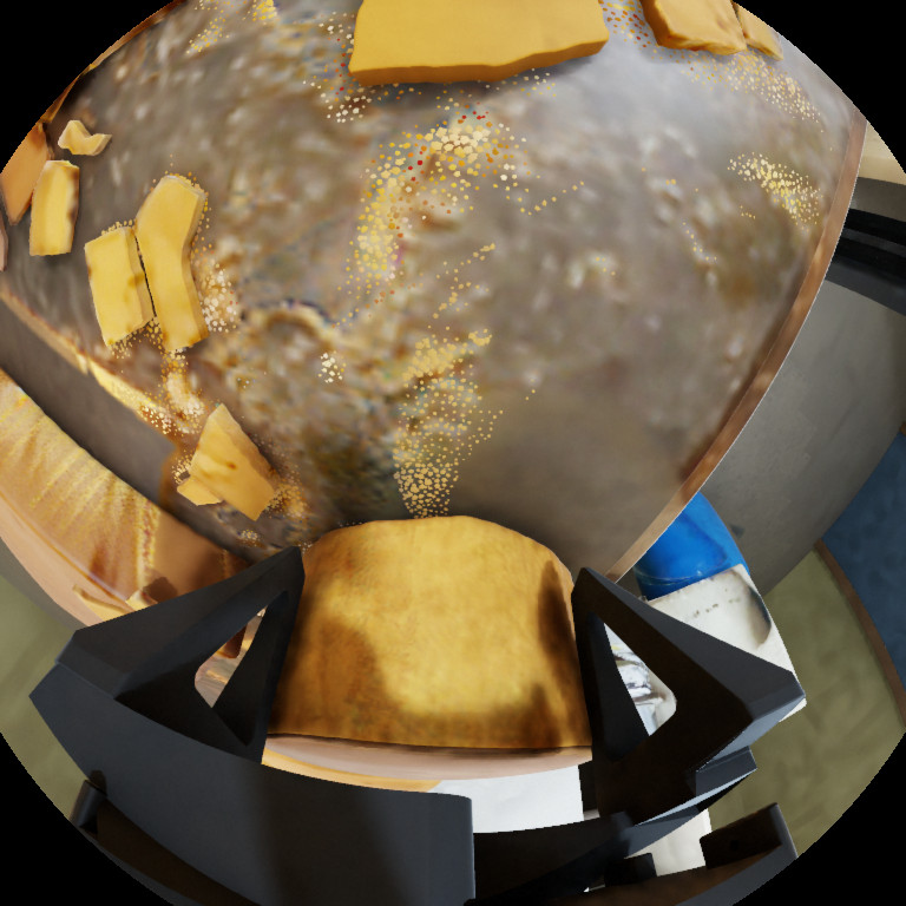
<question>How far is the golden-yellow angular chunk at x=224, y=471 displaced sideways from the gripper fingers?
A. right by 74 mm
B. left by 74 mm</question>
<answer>B. left by 74 mm</answer>
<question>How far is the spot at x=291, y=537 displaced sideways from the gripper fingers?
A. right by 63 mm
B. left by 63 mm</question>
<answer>B. left by 63 mm</answer>
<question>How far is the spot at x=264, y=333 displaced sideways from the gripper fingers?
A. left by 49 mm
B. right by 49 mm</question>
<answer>A. left by 49 mm</answer>
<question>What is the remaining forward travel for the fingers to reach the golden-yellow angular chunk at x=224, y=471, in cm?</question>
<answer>1.2 cm.</answer>
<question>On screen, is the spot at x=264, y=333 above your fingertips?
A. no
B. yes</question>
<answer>B. yes</answer>
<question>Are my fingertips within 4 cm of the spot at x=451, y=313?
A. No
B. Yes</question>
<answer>A. No</answer>
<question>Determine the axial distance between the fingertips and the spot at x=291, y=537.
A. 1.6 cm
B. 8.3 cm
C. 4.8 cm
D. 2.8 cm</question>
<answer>D. 2.8 cm</answer>
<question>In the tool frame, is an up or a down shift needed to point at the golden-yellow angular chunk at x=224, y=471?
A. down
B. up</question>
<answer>B. up</answer>
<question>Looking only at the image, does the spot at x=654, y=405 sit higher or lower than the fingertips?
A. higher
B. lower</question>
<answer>A. higher</answer>
